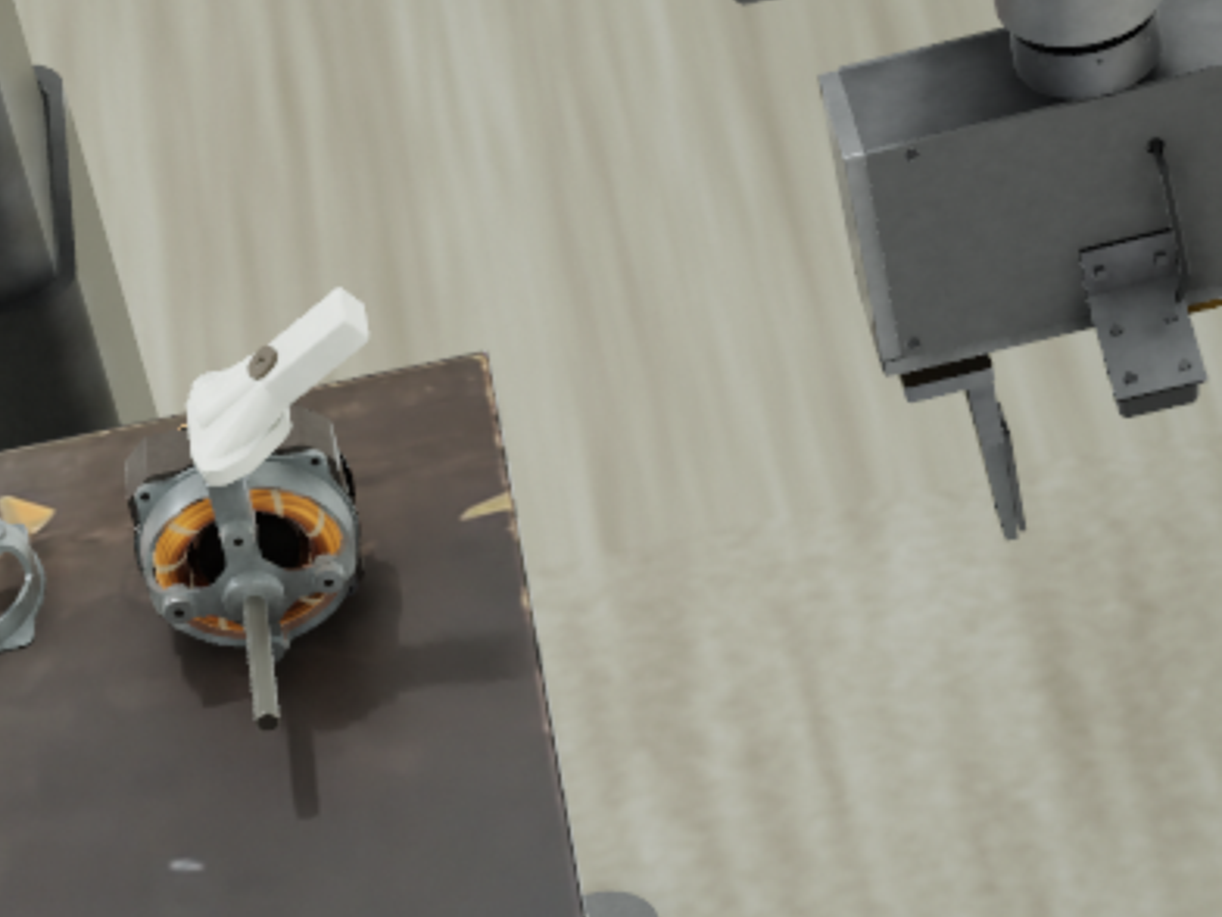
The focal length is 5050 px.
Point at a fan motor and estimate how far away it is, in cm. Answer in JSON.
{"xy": [216, 544], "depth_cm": 166.1}
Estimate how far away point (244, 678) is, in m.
1.675
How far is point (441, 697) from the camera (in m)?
1.649
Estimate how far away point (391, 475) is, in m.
1.735
